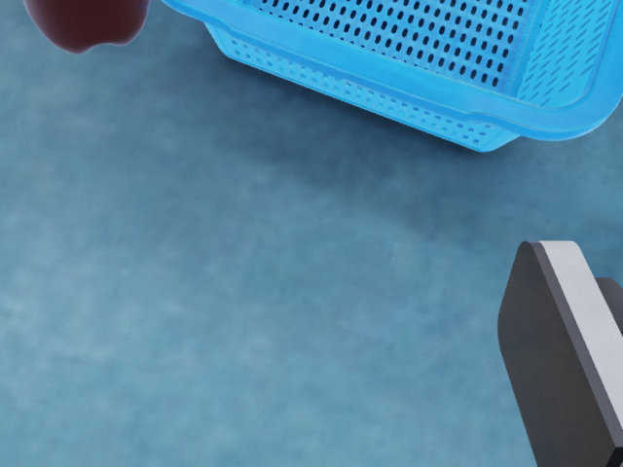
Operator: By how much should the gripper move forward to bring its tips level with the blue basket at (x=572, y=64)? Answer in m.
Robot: 0.306
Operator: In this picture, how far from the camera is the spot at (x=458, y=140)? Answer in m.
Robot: 0.497
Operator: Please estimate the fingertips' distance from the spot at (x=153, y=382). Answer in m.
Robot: 0.344
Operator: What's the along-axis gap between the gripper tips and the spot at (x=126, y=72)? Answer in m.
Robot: 0.378
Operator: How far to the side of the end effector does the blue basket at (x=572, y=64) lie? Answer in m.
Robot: right 0.186
